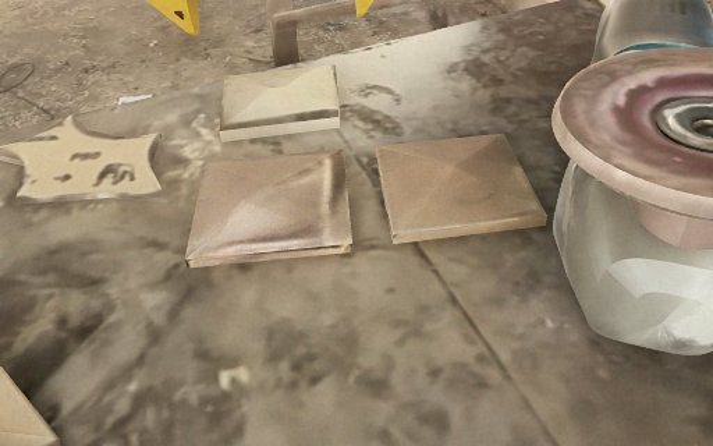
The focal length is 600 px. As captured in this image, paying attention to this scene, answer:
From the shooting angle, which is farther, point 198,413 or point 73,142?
point 73,142

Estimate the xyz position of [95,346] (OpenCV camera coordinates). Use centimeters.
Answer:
(-10.4, 4.9, 24.1)

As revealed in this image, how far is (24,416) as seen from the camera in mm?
205

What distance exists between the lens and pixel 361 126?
350 mm

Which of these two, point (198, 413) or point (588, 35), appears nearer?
point (198, 413)

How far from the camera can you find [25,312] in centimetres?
25.7

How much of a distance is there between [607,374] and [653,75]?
0.103m

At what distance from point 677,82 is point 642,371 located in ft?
0.327

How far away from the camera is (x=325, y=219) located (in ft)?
0.907

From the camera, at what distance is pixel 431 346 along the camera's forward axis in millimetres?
228

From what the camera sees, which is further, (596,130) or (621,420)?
(621,420)

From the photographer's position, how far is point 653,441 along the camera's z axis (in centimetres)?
19.4

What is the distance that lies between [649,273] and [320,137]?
20.8 centimetres

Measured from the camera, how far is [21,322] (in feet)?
0.831

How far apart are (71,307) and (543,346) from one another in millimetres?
195

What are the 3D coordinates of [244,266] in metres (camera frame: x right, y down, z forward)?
(-0.050, 0.020, 0.269)

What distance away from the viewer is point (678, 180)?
0.480ft

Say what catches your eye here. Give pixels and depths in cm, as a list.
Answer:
- square pyramid-topped block (463,184): 28.3 cm
- cream star-like cutout (60,165): 33.5 cm
